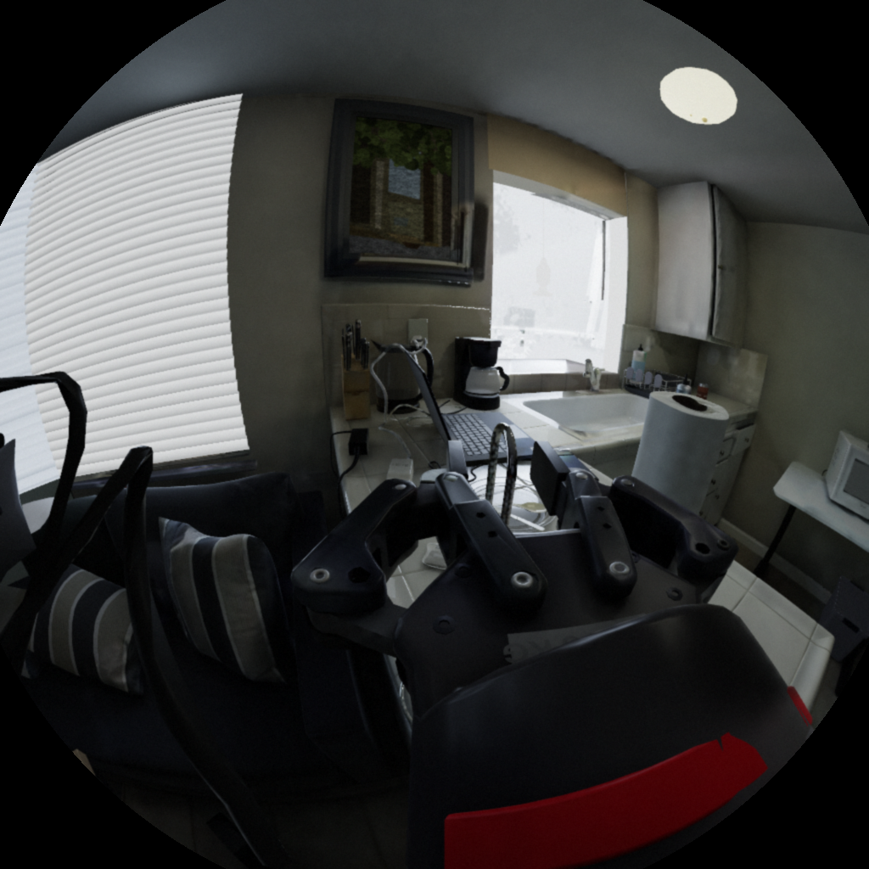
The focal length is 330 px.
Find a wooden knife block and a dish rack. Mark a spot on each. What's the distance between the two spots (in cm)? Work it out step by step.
Wooden knife block: pixel (356, 383), depth: about 101.5 cm
Dish rack: pixel (642, 389), depth: about 159.4 cm
Offset in the image plane: about 141.0 cm
Depth offset = 159.4 - 101.5 = 57.9 cm
Straight-line distance = sqrt(offset in the image plane^2 + depth offset^2) = sqrt(141.0^2 + 57.9^2) = 152.4 cm
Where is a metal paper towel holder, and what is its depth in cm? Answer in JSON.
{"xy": [505, 432], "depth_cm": 15.7}
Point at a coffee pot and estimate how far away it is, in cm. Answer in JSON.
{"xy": [489, 386], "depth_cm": 112.9}
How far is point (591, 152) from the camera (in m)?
1.103
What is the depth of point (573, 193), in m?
1.163
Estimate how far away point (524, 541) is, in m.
0.090
